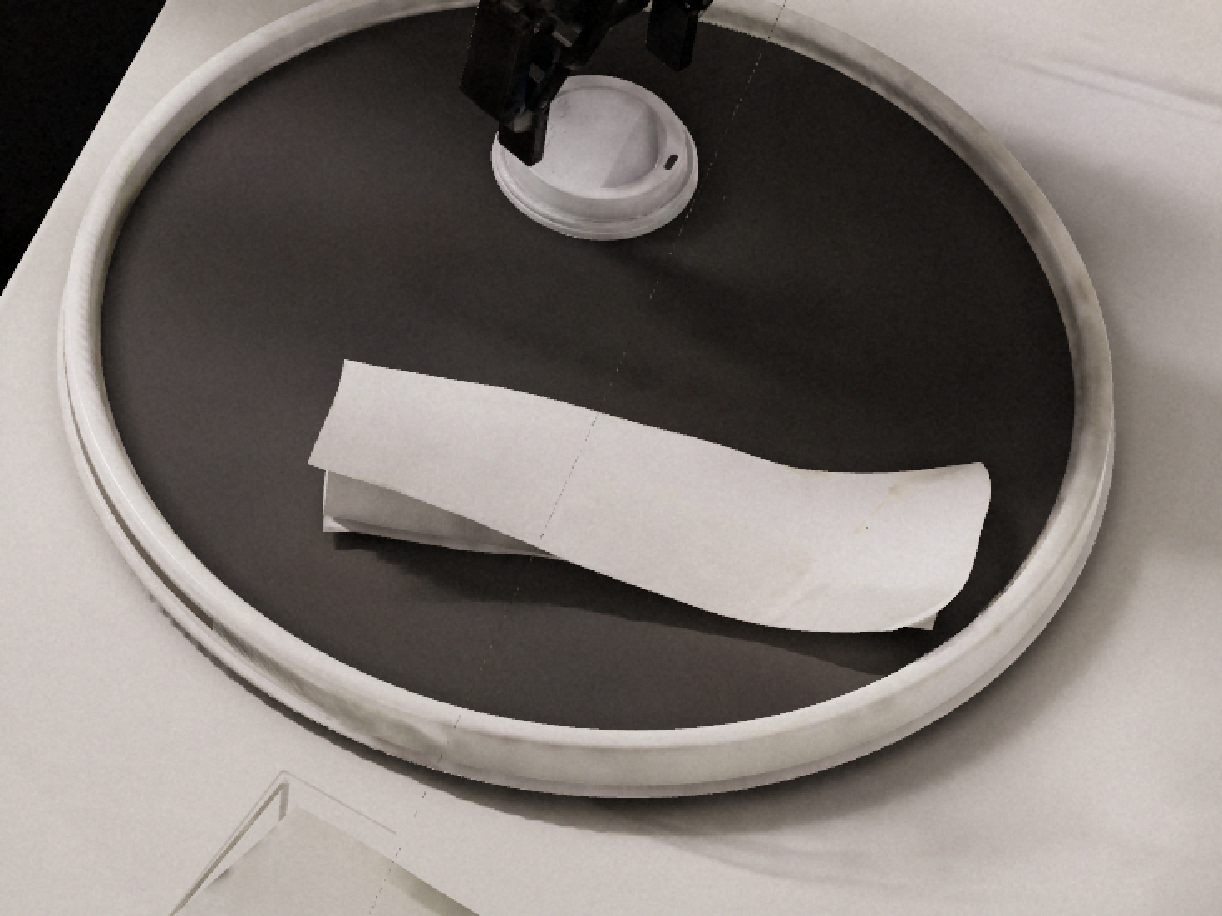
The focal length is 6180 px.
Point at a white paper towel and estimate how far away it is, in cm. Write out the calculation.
Pixel: (730, 557)
Endpoints: (311, 453), (974, 560)
Apparent size = sqrt((974 - 311)**2 + (560 - 453)**2) = 672 px
Physical size ~ 28.0 cm
Depth = focal length * physical size / apparent size = 6180 * 28.0 / 672 = 257.5 cm
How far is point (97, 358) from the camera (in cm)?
260.7
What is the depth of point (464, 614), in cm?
254.0
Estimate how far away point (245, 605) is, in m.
2.512
